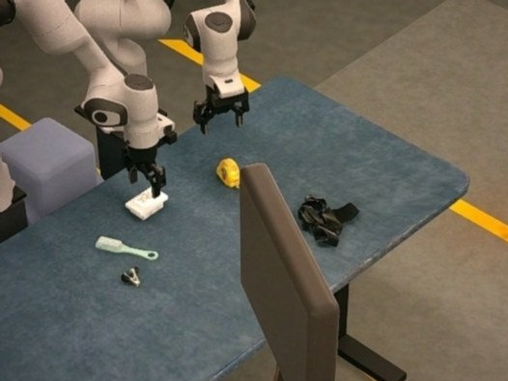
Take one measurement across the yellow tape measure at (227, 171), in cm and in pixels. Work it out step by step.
True span ≈ 7.5 cm
Edges: (227, 158), (227, 186)
Span in pixels = 186 − 158 = 28 px
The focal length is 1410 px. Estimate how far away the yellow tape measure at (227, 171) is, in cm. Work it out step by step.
Distance = focal length × true span ÷ span in pixels = 1410 × 7.5 ÷ 28 = 377.7 cm
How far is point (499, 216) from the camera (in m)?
4.880
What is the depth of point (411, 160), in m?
3.876
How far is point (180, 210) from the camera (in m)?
3.693
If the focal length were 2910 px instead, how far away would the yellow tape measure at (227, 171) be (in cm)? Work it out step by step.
Distance = focal length × true span ÷ span in pixels = 2910 × 7.5 ÷ 28 = 779.5 cm
